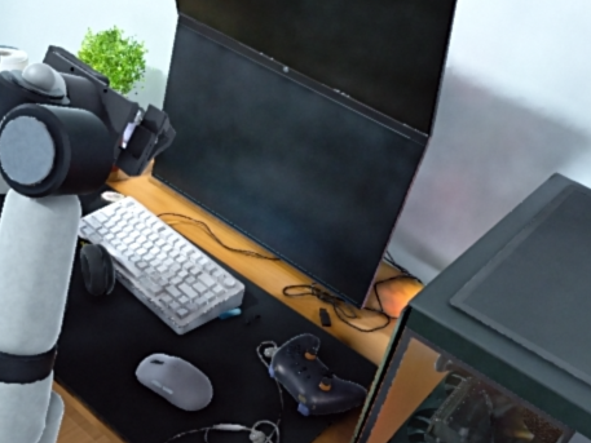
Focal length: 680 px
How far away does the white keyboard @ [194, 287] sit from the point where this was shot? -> about 110.6 cm
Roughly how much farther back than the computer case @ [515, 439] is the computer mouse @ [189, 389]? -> about 31.7 cm
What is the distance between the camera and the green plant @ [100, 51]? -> about 149.4 cm
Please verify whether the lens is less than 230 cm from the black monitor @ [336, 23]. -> yep
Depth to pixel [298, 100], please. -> about 114.4 cm
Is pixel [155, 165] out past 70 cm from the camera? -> yep
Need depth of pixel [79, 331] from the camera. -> about 101.8 cm
